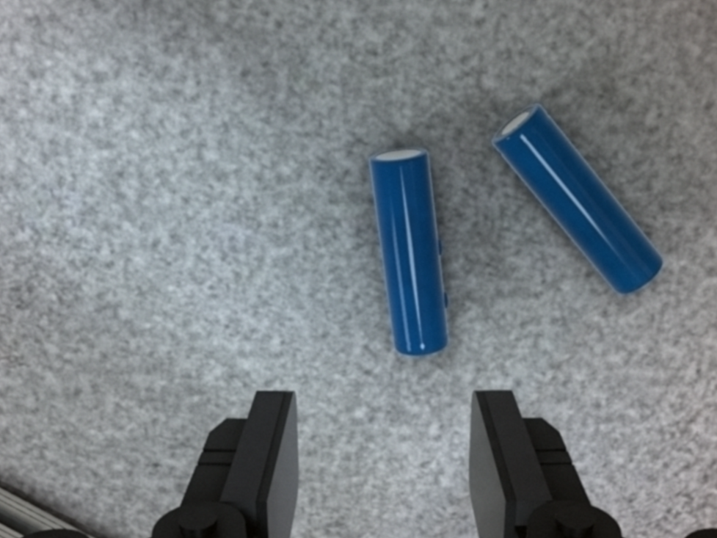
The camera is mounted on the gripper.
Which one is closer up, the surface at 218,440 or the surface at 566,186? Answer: The surface at 218,440
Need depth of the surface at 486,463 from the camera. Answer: 13.9 cm
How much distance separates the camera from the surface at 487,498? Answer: 13.7 cm
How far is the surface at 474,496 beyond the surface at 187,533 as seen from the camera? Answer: 4.2 cm
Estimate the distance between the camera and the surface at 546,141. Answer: 25.1 cm
